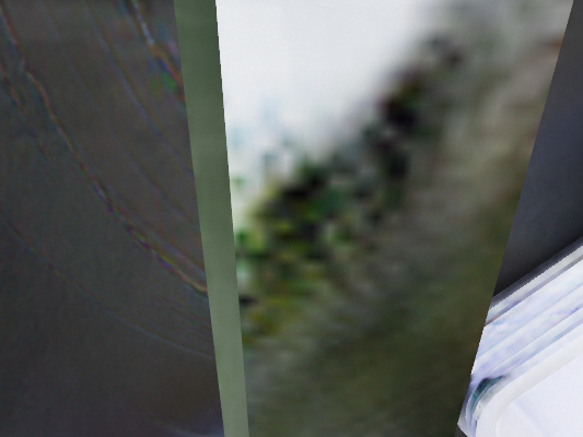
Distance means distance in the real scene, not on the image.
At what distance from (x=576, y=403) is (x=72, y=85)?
0.860 ft

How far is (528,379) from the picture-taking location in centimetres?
30.1

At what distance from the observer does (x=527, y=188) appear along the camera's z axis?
1.128 feet

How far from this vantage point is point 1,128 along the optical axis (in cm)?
29.2

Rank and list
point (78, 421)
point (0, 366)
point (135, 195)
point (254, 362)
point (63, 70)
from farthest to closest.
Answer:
point (78, 421) > point (0, 366) > point (135, 195) > point (63, 70) > point (254, 362)

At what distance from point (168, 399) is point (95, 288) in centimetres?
7.3

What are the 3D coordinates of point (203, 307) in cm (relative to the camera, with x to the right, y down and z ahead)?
(-4.0, 4.1, 34.7)

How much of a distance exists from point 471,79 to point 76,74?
10.45 inches

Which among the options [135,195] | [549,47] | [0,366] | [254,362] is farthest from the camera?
[0,366]

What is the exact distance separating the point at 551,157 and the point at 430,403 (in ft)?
0.961

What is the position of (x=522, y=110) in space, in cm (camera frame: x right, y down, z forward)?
(1.3, -0.6, 4.3)

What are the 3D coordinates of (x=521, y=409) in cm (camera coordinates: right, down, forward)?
(10.4, 8.6, 34.6)

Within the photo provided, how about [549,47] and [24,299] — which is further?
[24,299]

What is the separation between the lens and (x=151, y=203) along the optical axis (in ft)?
1.042

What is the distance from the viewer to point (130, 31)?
0.282 meters

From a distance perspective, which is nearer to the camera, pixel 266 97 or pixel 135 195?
pixel 266 97

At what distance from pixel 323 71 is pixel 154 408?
13.86 inches

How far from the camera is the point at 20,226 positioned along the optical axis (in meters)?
0.313

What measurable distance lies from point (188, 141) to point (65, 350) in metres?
0.117

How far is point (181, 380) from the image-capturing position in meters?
0.366

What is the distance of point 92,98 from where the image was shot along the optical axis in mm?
292

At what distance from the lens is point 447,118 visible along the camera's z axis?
4.4cm

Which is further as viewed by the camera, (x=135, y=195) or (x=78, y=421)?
(x=78, y=421)
